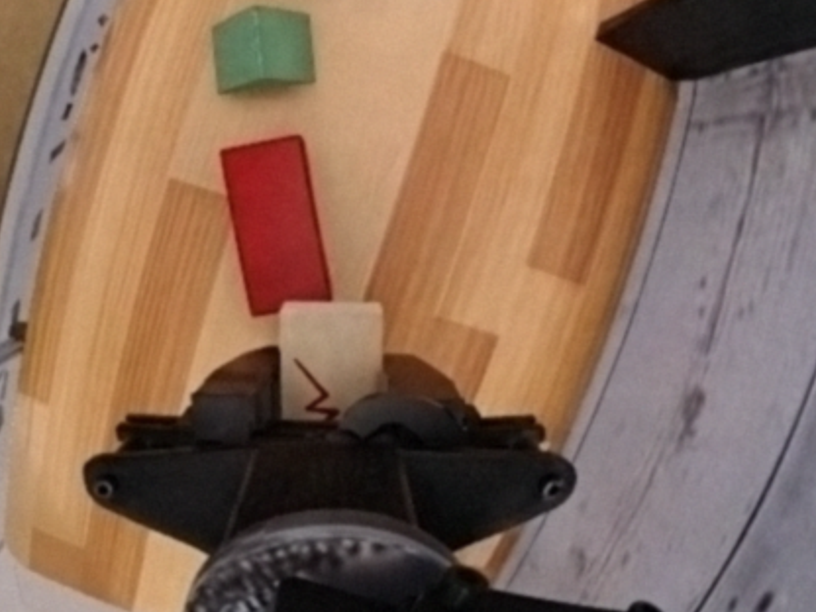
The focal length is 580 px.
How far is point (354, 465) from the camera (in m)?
0.098
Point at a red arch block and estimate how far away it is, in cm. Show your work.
Position in the image: (275, 181)
Edge pixels: (235, 233), (317, 218)
Span in the image = sqrt((317 - 235)^2 + (233 - 218)^2) = 83 px
Actual span ≈ 2.9 cm
Depth = focal length * actual span / span in the image = 580 * 2.9 / 83 = 20.3 cm
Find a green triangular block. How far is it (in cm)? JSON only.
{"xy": [267, 42], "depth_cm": 20.7}
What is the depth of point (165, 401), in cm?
23.8
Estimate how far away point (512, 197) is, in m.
0.232
